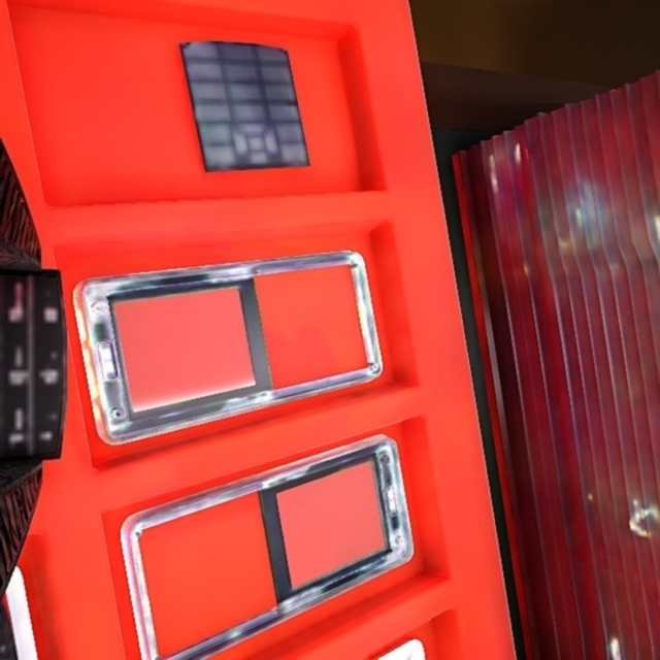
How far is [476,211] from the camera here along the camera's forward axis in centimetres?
38.4

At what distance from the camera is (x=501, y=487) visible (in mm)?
390

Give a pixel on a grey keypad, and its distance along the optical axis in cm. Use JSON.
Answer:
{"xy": [244, 98], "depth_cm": 29.5}

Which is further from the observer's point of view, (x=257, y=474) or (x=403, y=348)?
(x=403, y=348)

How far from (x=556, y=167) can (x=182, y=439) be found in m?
0.209

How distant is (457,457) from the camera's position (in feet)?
1.094

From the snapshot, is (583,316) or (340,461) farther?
(583,316)

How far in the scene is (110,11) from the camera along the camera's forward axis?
0.264 meters

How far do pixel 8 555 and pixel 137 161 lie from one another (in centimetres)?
15.3

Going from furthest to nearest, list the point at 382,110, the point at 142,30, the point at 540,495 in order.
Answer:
1. the point at 540,495
2. the point at 382,110
3. the point at 142,30

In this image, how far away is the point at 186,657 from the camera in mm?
260

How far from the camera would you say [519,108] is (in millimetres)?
429

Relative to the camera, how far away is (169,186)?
0.275 meters

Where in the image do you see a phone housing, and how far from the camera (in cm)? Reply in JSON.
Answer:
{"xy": [193, 342], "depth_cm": 27.4}

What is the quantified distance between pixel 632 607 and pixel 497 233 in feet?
0.610

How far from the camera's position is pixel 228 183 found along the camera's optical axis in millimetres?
290

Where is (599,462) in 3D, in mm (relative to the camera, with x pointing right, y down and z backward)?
(124, 61, -345)

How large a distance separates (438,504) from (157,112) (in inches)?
7.79

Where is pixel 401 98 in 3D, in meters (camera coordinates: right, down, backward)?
(0.032, -0.102, -0.331)
